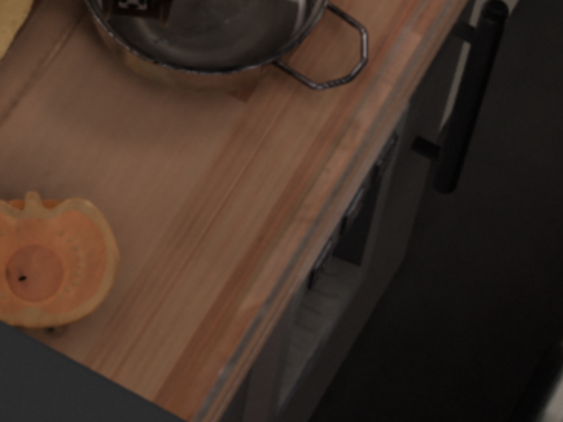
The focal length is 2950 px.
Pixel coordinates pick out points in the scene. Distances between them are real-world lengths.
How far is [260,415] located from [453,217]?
0.384 meters

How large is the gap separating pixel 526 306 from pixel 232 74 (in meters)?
0.599

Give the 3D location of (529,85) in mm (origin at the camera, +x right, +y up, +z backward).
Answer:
(148, 75, -1755)

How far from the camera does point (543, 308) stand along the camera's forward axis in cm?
169.1

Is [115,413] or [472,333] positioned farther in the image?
[472,333]

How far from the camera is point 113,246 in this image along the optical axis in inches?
42.20

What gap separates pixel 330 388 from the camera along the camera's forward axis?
1.657 meters

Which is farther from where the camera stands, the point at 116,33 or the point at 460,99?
the point at 460,99

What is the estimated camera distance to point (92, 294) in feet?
3.512

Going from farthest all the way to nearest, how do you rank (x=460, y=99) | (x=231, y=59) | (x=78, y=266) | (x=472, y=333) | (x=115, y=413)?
(x=472, y=333) > (x=460, y=99) > (x=231, y=59) > (x=78, y=266) > (x=115, y=413)

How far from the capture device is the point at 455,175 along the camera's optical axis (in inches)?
57.09

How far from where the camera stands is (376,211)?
1361 millimetres

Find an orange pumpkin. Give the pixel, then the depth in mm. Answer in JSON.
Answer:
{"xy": [13, 260], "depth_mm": 1069}

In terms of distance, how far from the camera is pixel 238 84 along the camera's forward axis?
1.131m

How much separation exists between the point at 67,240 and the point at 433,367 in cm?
62.5

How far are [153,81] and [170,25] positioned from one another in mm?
29

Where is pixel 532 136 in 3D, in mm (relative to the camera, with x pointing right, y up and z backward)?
(148, 44, -1740)

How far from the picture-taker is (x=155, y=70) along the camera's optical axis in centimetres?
112.4
